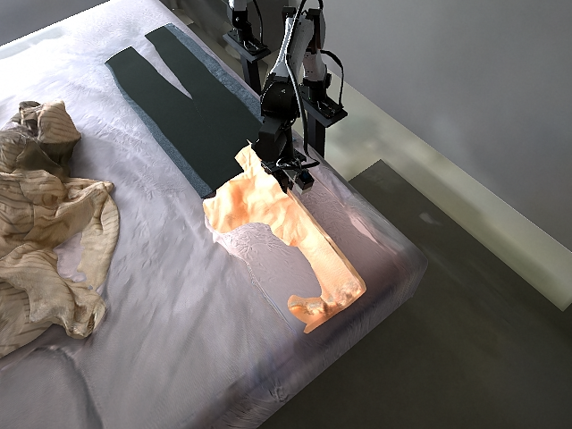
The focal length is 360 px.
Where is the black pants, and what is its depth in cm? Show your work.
Position in the image: (208, 127)
Endpoints: (151, 134), (228, 74)
Apparent span = √((228 − 151)² + (134 − 74)²) = 98 px
Physical span ≈ 37.2 cm
Distance from the camera = focal length × physical span ÷ apparent span = 360 × 37.2 ÷ 98 = 136.7 cm
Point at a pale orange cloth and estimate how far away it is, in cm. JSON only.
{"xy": [280, 214], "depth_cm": 106.0}
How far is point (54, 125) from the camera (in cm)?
116.2
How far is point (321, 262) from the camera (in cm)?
97.2
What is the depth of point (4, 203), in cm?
102.1
